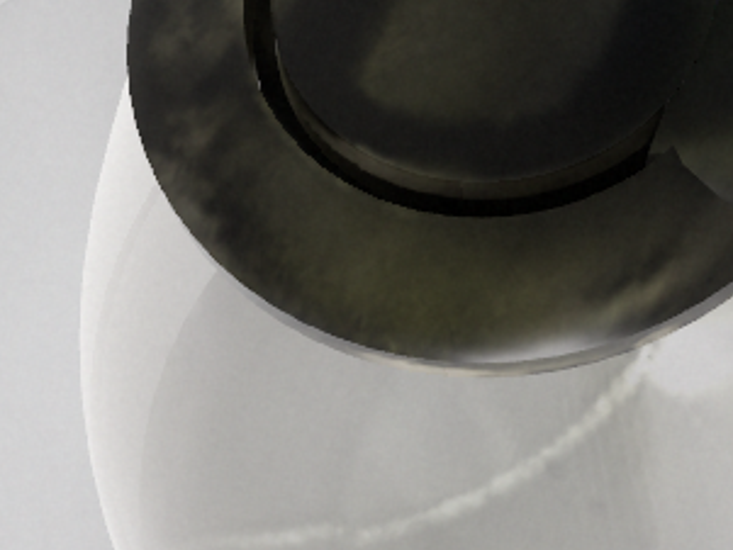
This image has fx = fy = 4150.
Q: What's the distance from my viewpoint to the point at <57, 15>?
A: 86.3 cm
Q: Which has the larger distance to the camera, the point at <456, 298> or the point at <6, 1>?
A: the point at <6, 1>
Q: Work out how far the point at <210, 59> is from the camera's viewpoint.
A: 58.4 cm
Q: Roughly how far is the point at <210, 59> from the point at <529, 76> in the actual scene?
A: 4.7 cm
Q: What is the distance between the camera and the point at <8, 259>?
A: 83.9 cm
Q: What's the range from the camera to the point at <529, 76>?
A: 56.9 cm
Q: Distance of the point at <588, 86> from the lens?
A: 56.7 cm
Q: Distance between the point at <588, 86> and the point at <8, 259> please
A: 29.2 cm
